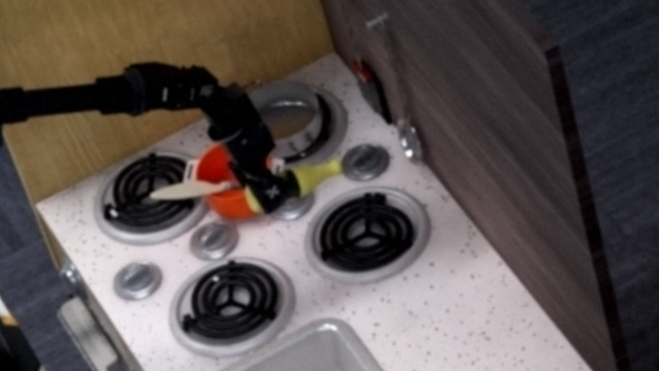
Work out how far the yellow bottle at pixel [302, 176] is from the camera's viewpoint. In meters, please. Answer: 3.59
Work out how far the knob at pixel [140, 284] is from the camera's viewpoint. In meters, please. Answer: 3.67
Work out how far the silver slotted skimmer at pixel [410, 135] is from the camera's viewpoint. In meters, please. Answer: 3.69
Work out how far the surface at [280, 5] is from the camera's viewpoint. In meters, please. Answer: 3.79
